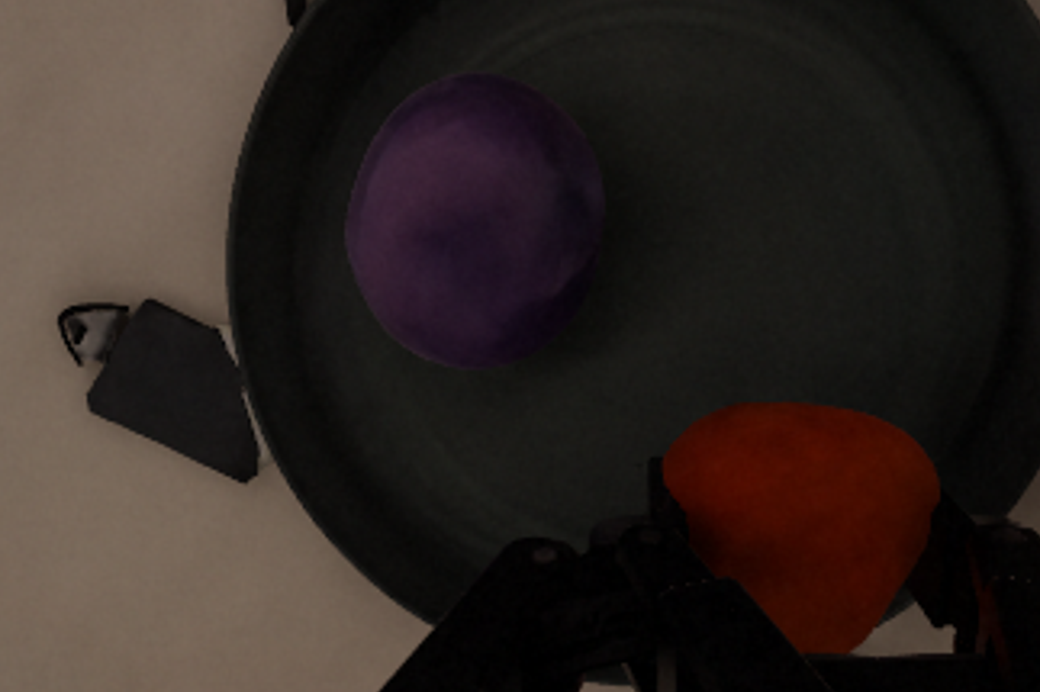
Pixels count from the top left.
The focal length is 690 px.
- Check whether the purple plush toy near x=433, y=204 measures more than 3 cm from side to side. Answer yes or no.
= yes
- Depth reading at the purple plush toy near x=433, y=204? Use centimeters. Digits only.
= 15.3
